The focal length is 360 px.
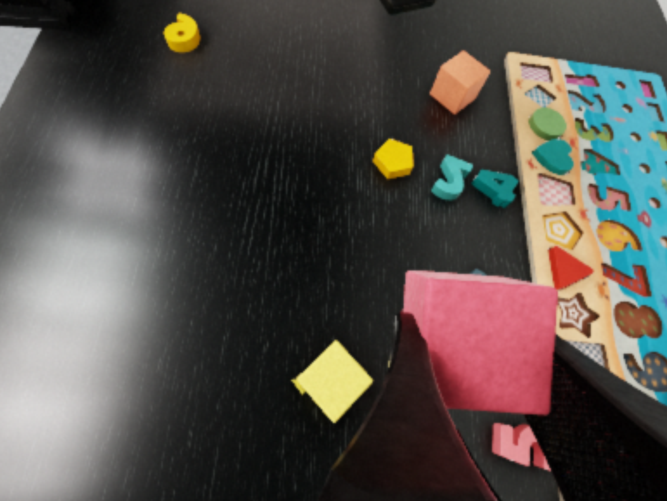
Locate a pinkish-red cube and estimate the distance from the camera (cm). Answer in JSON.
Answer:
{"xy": [505, 347], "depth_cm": 9.5}

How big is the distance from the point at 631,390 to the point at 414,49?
392 millimetres

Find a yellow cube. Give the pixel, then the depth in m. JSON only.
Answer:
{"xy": [331, 385], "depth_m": 0.223}

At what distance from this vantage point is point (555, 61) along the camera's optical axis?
14.92 inches

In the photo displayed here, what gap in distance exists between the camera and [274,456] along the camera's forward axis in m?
0.238

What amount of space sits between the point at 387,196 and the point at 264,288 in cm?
13.0

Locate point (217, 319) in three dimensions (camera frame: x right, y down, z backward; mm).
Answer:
(-83, 50, -267)

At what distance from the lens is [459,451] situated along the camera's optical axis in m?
0.057

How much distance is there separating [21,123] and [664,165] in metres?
0.590

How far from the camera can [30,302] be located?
10.40 inches

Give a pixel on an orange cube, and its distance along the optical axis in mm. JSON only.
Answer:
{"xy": [468, 71], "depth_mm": 325}

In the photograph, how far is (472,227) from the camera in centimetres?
30.6

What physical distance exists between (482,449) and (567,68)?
391 mm

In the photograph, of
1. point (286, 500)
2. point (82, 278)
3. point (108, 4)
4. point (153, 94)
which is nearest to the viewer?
point (286, 500)

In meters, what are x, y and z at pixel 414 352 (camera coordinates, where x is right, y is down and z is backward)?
(0.020, 0.025, -0.089)

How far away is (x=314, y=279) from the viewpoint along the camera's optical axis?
28.2 centimetres

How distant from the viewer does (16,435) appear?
23.5cm

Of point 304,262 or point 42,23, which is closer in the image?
point 304,262

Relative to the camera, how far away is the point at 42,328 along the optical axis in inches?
10.18

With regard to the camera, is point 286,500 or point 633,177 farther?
point 633,177
